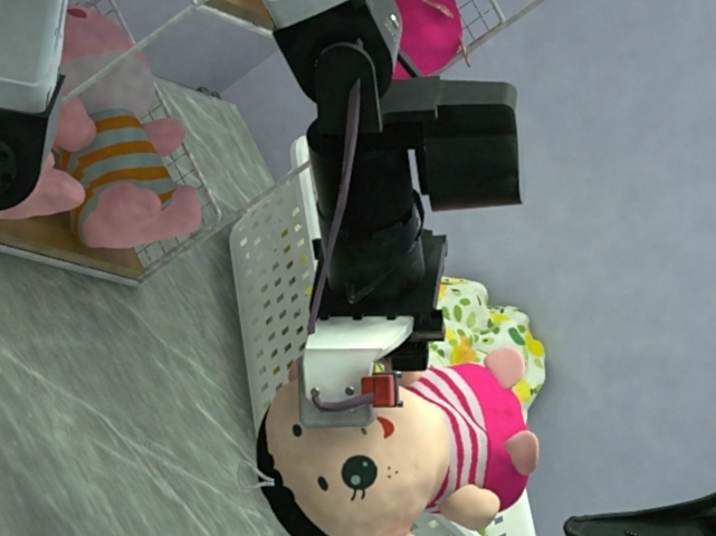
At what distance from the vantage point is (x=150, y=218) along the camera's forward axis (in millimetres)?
2748

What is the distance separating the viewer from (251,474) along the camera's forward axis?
2849 mm

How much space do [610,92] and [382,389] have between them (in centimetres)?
76.7

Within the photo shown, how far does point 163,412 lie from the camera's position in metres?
2.781

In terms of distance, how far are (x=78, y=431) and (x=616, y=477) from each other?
54.3 cm

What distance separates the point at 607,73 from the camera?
10.170 feet

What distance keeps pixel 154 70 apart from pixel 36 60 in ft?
2.547

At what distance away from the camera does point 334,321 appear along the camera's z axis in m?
2.447

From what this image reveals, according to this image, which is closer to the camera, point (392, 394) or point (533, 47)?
point (392, 394)

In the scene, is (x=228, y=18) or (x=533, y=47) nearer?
(x=228, y=18)

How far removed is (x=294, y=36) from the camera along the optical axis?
92.98 inches

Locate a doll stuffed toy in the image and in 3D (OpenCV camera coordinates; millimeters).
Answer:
(413, 466), at (33, 118, 2489)

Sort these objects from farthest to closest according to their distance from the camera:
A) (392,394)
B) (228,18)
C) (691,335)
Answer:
(691,335) > (228,18) > (392,394)

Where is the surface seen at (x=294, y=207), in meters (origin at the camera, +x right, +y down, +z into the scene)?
(-0.046, -0.044, 2.998)

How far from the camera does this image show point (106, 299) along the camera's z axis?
9.212ft

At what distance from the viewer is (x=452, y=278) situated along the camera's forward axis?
309.5 cm

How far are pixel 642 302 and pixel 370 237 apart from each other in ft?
2.190

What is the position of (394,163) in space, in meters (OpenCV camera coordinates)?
(0.021, -0.060, 2.402)
